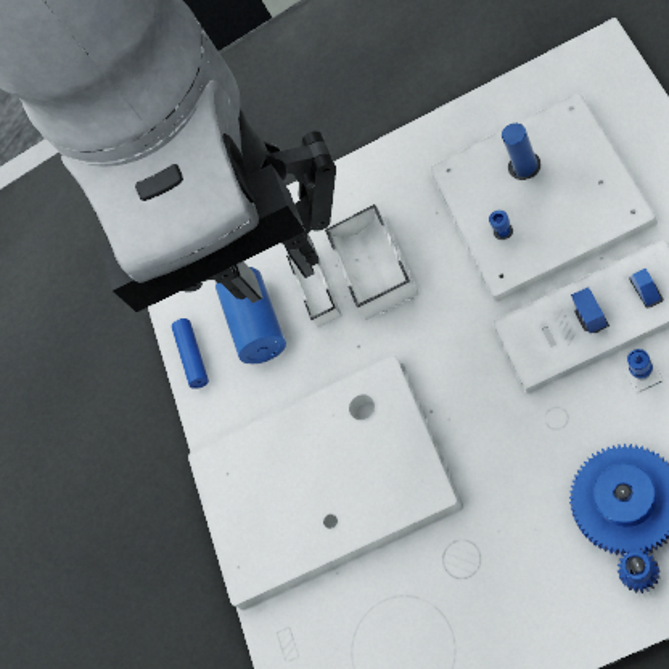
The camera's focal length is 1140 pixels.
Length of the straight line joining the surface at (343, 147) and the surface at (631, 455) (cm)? 31cm.
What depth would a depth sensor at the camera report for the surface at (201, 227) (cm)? 49cm.
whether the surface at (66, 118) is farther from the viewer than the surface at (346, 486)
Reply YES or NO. NO.
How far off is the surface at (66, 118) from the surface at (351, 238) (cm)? 33cm.
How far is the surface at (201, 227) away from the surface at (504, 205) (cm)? 30cm.
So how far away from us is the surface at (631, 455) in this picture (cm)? 66cm.
